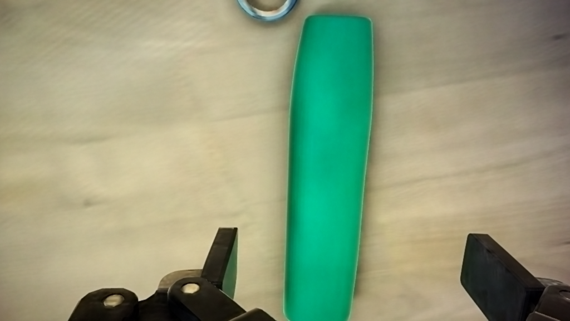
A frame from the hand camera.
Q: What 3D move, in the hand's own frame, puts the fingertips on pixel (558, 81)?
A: right by 13.7 cm; up by 5.3 cm; forward by 9.5 cm
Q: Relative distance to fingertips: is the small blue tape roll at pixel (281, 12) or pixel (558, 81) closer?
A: the small blue tape roll at pixel (281, 12)
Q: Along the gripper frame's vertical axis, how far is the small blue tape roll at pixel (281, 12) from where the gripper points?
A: up by 9.0 cm
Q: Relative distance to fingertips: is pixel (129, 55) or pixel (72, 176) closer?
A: pixel (129, 55)
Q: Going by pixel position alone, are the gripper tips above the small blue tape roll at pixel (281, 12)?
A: no
